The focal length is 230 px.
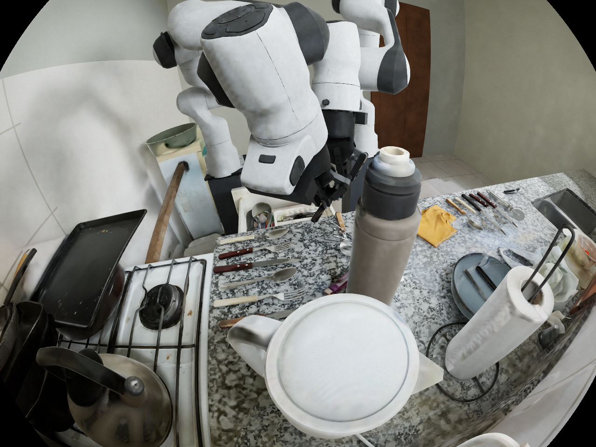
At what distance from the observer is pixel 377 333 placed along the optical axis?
0.14 metres

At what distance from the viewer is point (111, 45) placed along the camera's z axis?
0.65 m

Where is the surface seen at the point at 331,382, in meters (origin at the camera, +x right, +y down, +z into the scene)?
(0.021, 0.098, 0.118)

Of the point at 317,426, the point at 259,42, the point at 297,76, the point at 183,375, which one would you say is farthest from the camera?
the point at 183,375

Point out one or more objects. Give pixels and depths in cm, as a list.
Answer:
- stove grate (196, 402): 28.3 cm
- thermos (396, 215): 20.1 cm
- steel kettle (143, 407): 20.2 cm
- white kettle (323, 386): 11.8 cm
- cream handled fork (221, 304): 43.3 cm
- black baking tray (79, 263): 42.6 cm

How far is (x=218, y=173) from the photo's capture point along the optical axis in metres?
0.90

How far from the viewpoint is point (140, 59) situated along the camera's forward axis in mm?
987

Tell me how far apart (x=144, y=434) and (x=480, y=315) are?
0.51 metres

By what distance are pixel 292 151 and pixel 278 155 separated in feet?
0.06

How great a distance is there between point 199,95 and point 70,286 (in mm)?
743

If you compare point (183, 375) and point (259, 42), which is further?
point (183, 375)

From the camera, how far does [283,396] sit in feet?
0.41

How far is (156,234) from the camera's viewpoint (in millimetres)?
731

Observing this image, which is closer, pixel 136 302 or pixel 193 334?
pixel 193 334

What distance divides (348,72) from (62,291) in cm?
79.9

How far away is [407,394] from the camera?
4.44 inches

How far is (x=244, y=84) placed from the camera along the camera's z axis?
0.553ft

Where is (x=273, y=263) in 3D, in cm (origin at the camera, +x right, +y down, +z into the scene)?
(-5.5, 9.0, 51.4)
